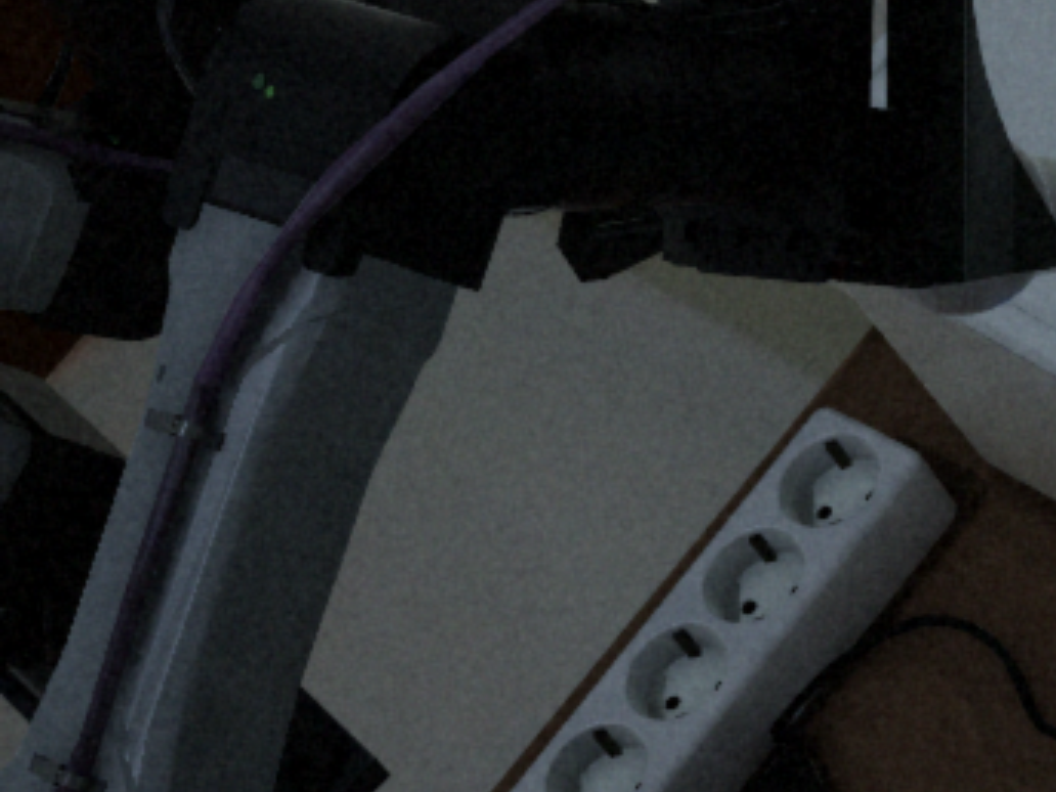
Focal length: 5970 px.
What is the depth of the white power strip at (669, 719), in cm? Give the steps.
Real span ≈ 6.2 cm
Endpoints: (608, 670), (745, 780)
Apparent span = √((745 - 608)² + (780 - 670)²) = 176 px
Distance from the camera = focal length × real span / apparent span = 5970 × 6.2 / 176 = 210.3 cm
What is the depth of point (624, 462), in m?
2.951
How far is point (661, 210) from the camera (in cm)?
172.7
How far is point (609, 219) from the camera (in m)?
2.077
